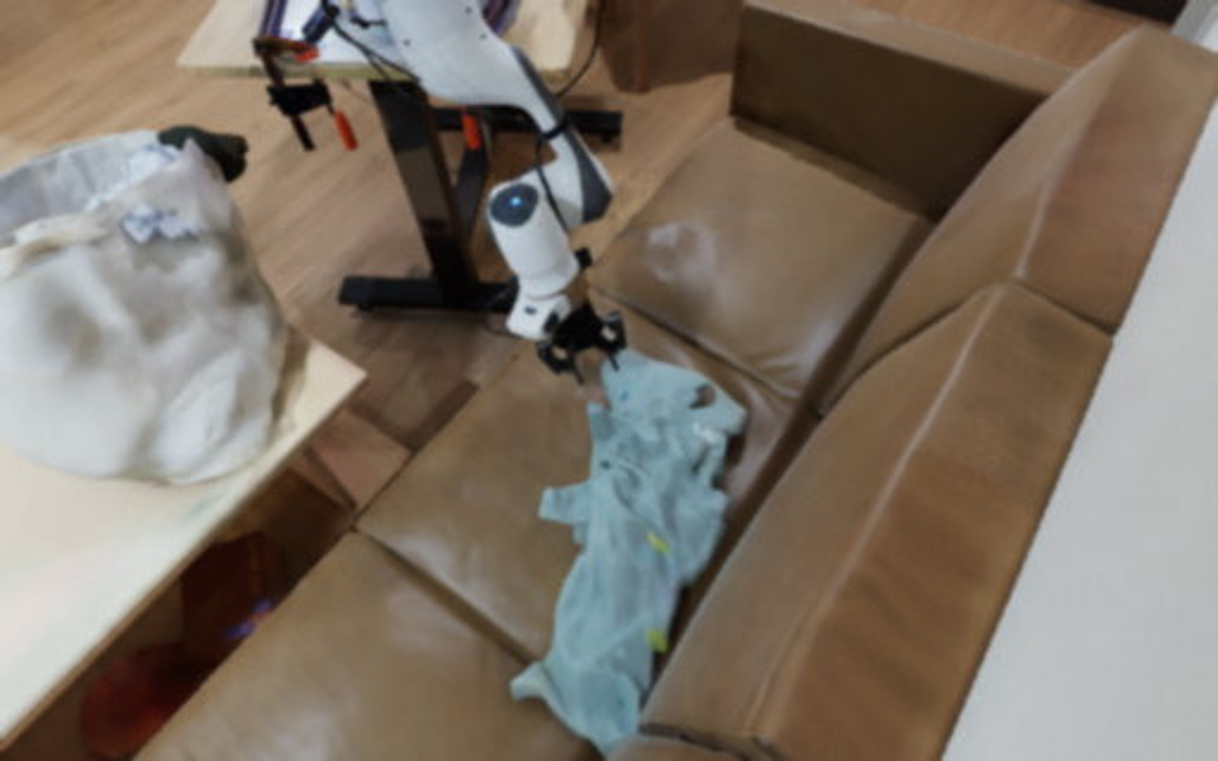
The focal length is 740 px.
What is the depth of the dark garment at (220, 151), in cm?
118.2
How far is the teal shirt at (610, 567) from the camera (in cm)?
111.5
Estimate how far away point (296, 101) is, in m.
1.298
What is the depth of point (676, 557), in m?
1.069
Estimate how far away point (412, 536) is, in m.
1.125
